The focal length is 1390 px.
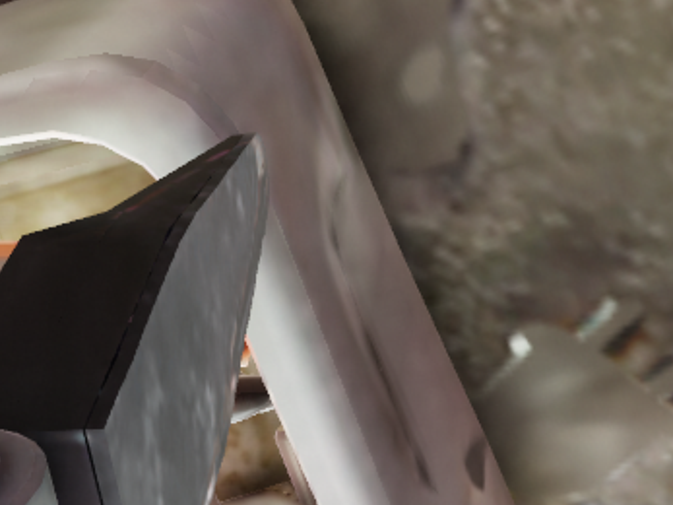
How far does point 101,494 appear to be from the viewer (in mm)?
85

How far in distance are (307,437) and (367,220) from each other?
3.01 inches

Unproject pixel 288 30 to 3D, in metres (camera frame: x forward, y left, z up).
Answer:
(0.237, 0.008, 0.037)

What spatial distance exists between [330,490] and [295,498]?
0.07 m

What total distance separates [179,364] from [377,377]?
0.13 metres

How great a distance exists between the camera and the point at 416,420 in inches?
9.59

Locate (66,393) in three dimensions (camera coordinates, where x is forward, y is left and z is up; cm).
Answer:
(8.7, 1.6, -0.9)

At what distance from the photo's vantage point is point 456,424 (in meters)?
0.27

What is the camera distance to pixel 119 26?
0.665 feet

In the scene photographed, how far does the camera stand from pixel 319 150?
23.2 cm

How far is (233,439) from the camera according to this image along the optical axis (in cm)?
25.8

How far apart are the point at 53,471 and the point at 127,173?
15.2 cm

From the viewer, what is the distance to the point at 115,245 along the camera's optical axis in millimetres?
104

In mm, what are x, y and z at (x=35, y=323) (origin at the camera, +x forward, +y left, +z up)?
(95, 20, -5)

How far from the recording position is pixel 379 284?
0.25m

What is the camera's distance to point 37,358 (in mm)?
91
